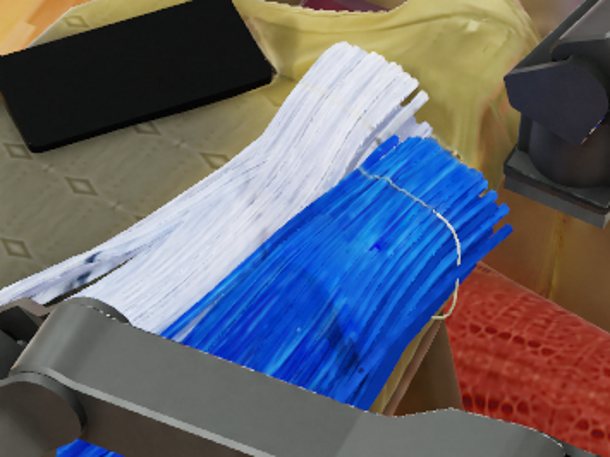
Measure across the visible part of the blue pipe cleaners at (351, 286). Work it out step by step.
Real size: about 9.4 cm
Endpoints: (290, 218), (405, 347)
Apparent size = sqrt((405 - 290)^2 + (347 - 218)^2) = 173 px
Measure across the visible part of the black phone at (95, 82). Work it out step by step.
Real size: about 15.1 cm
Endpoints: (5, 109), (252, 37)
Apparent size = sqrt((252 - 5)^2 + (109 - 37)^2) = 257 px
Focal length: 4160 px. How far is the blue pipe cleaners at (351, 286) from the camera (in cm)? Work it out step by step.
Depth = focal length * real size / apparent size = 4160 * 9.4 / 173 = 226.0 cm
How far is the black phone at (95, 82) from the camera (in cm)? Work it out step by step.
Depth = focal length * real size / apparent size = 4160 * 15.1 / 257 = 244.4 cm
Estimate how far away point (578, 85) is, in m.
2.19
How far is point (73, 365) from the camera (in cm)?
162.8
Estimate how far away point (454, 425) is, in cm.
160.5
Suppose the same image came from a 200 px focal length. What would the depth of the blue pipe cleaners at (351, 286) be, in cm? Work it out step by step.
Depth = focal length * real size / apparent size = 200 * 9.4 / 173 = 10.9 cm
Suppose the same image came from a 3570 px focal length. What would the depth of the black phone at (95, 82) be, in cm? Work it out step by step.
Depth = focal length * real size / apparent size = 3570 * 15.1 / 257 = 209.8 cm
